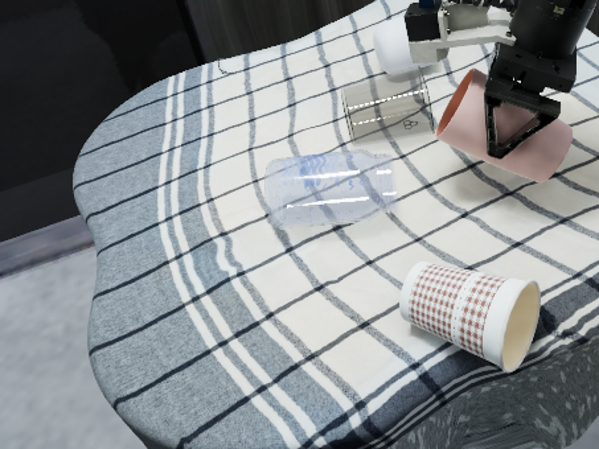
viewer distance to the checkered paper cup located at x=434, y=297 - 53 cm
measured depth of the clear blue plastic bottle located at x=348, y=174 - 64 cm
the clear blue plastic bottle located at x=348, y=174–point x=460, y=417 distance - 24 cm
camera range to the grey clear square cup located at x=401, y=118 - 73 cm
distance camera to point x=410, y=139 - 76 cm
point x=597, y=291 z distance from camera - 56 cm
point x=503, y=221 or point x=437, y=73 nearer camera - point x=503, y=221
